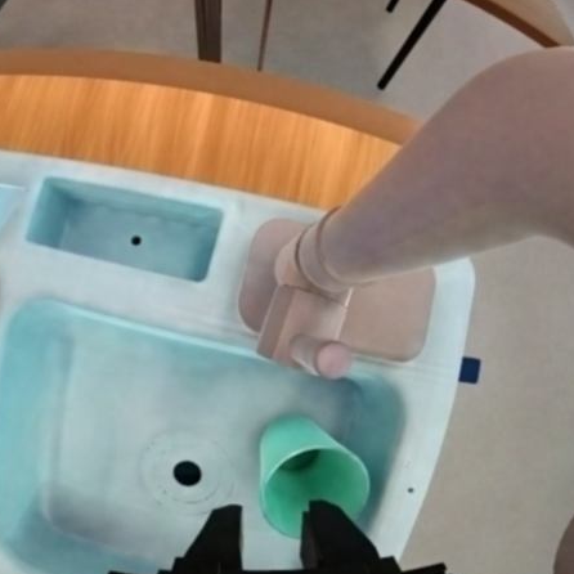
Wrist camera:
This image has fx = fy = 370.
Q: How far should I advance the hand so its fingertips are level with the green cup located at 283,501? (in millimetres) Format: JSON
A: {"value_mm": 50}
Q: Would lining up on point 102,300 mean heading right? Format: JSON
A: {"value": false}
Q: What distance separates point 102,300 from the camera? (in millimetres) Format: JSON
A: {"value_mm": 154}
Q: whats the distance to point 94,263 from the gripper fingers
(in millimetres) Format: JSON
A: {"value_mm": 135}
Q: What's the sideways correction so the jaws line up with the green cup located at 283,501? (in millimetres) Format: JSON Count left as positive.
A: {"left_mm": -8}
